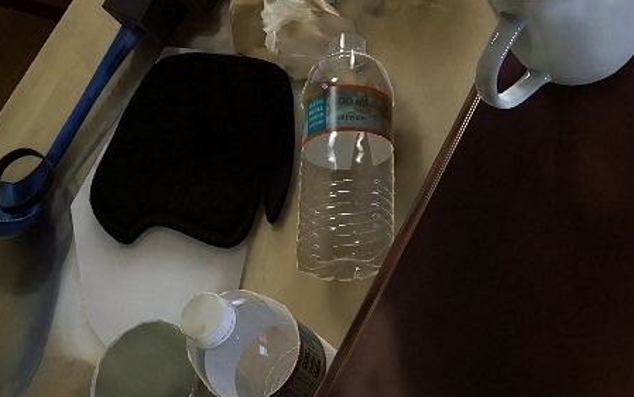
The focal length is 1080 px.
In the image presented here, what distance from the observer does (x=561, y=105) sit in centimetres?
60.2

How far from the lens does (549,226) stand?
57.3 cm

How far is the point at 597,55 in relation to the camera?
1.840 feet

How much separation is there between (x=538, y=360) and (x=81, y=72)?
1.983 ft

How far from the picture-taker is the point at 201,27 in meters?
0.973

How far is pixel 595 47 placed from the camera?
21.81 inches

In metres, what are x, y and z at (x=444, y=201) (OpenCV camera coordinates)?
(0.072, 0.002, 0.607)

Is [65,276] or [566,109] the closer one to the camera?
[566,109]

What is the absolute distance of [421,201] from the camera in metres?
0.616

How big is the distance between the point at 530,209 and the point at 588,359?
90mm

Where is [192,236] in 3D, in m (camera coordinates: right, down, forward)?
(-0.098, 0.030, 0.865)

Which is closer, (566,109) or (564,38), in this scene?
(564,38)

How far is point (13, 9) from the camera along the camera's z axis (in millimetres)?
2318

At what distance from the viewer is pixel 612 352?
20.89 inches

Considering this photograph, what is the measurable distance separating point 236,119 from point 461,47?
0.640ft

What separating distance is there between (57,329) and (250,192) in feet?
0.638

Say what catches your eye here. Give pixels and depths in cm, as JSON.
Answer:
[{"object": "clear plastic bottle", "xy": [338, 137], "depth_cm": 78.1}, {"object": "black cloth", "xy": [174, 154], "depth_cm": 90.8}]

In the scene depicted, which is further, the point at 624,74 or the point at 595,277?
the point at 624,74
